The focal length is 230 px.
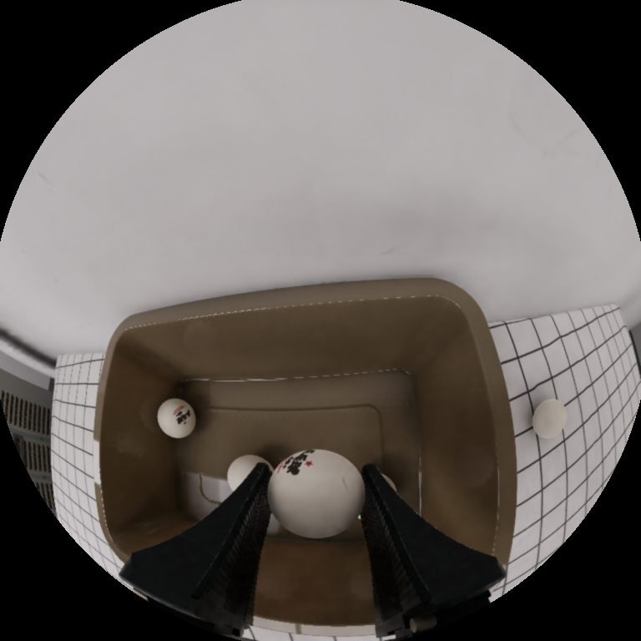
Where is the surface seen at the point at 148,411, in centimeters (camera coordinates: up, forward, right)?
(-8.8, 16.3, -16.7)

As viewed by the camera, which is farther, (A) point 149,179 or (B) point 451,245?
(B) point 451,245

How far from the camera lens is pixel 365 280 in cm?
13.7

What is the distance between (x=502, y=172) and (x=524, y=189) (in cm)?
2.2

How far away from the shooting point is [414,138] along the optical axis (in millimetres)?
61

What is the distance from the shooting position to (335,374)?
19.9cm

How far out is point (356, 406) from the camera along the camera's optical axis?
0.606ft

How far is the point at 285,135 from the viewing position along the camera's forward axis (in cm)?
6.2

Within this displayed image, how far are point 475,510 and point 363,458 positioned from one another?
10.1 centimetres

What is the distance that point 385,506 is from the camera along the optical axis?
0.054 metres

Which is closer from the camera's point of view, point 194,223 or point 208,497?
point 194,223

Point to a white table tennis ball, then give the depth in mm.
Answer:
(317, 511), 56 mm

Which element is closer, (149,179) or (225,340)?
(149,179)

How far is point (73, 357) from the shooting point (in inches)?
10.38

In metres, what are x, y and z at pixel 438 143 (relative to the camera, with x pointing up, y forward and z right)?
(0.069, 0.061, 0.046)

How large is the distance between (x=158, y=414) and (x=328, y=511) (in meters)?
0.187

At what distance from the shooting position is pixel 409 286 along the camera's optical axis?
13.2cm

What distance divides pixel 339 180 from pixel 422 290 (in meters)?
0.083
